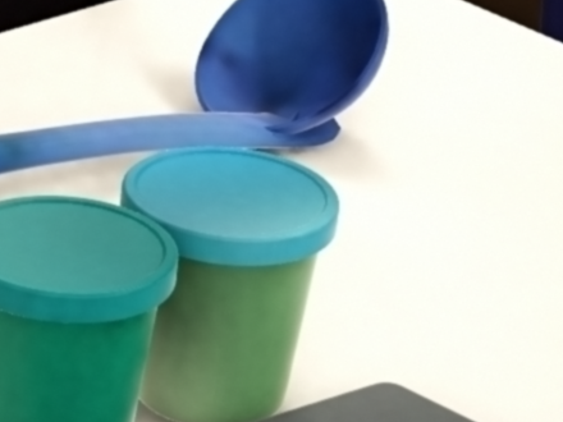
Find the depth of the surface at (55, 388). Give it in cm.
about 109.1 centimeters
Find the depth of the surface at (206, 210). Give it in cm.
about 113.7 centimeters
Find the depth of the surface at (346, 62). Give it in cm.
about 139.9 centimeters
